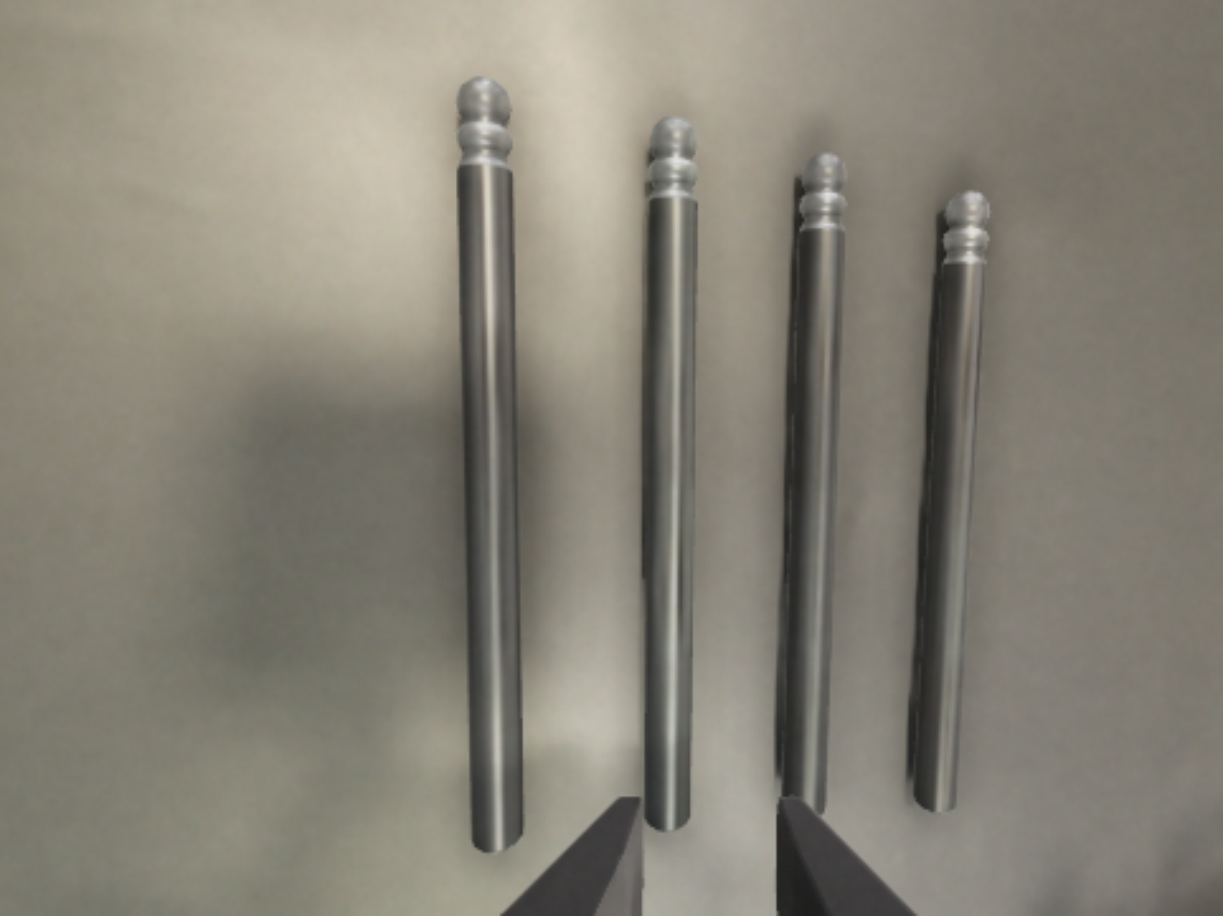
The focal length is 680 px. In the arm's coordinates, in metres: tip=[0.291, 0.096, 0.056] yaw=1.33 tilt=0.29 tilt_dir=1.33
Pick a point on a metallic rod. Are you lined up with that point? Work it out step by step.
Metallic rod: pixel (498, 417)
Spot straight below the gripper: (622, 628)
Gap right in the image ≈ -0.024 m
Gap up in the image ≈ 0.047 m
Image right, in the arm's axes = (cos(yaw), sin(yaw)) = (cos(1.33), sin(1.33)) = (0.238, 0.971)
Image up, in the arm's axes = (-sin(yaw), cos(yaw)) = (-0.971, 0.238)
Move = gap right × image right + gap up × image up = -0.024 × (0.238, 0.971) + 0.047 × (-0.971, 0.238) = (-0.051, -0.012) m
Target = tip + move = (0.291, 0.096) + (-0.051, -0.012) = (0.240, 0.084) m
Length of the move = √((-0.051)² + (-0.012)²) = 0.052 m
Lined up (within 0.02 m)? 0.052 ≥ 0.02, so no
